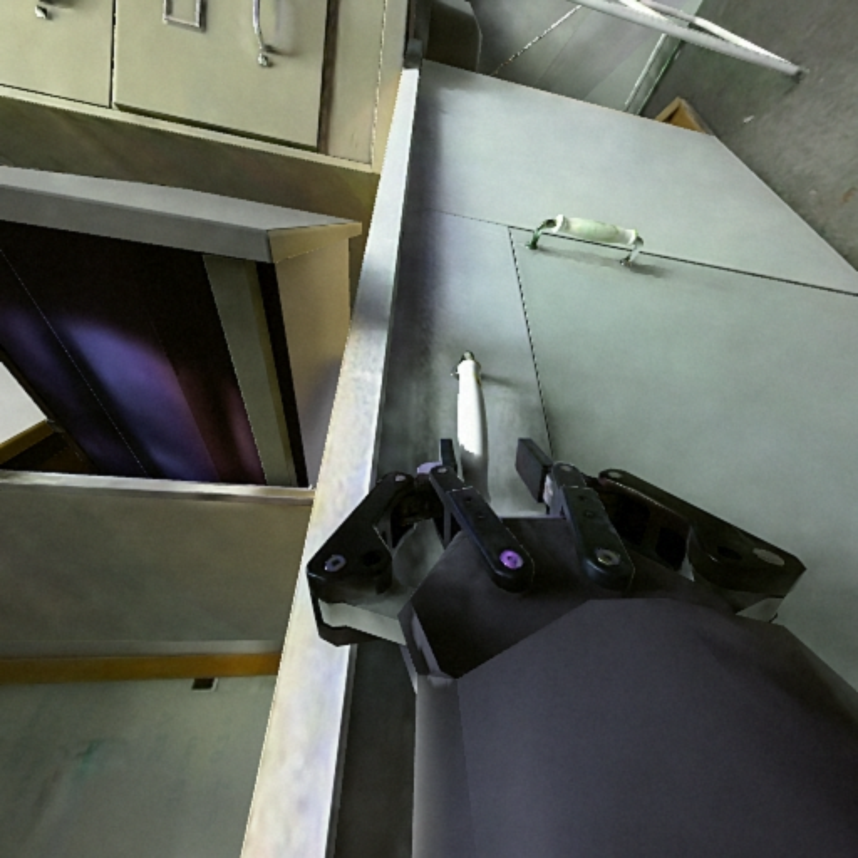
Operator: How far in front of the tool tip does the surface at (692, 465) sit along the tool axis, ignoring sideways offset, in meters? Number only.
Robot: 0.045
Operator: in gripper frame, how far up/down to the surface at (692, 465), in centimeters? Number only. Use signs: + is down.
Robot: 3.4
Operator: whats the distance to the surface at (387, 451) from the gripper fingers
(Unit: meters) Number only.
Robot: 0.064
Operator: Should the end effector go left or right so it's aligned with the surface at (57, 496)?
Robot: left
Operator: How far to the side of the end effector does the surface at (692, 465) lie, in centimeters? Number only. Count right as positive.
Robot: 18.4
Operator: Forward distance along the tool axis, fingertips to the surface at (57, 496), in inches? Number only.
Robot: 3.4
